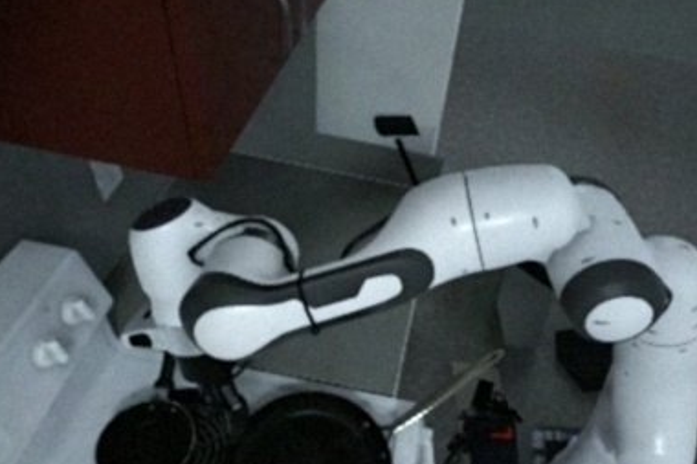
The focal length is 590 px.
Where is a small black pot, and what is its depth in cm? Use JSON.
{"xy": [134, 463], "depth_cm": 92.4}
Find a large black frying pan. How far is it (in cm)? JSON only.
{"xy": [327, 446], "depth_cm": 97.4}
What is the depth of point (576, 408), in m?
2.091
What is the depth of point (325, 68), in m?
1.284
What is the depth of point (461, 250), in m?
0.602
